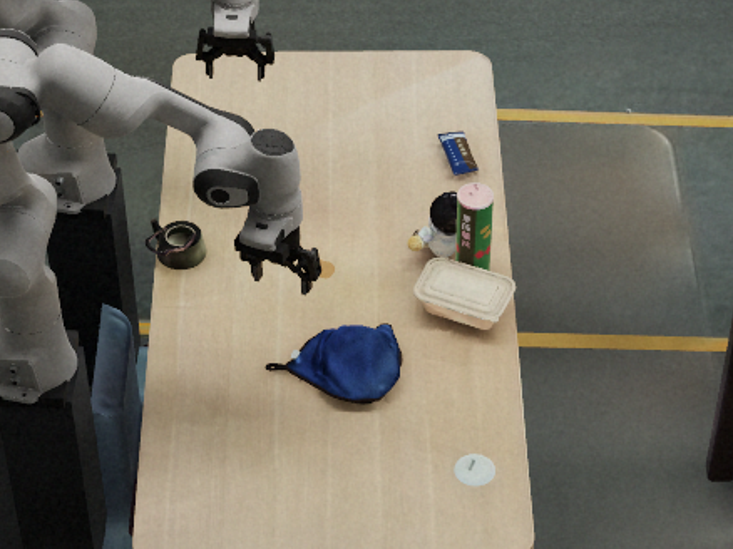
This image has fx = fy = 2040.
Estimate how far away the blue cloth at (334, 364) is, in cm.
380.8
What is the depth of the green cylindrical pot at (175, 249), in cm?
416.5
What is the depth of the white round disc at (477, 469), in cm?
359.4
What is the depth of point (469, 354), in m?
3.829
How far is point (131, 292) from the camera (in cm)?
437.8
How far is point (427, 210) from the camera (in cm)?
411.0
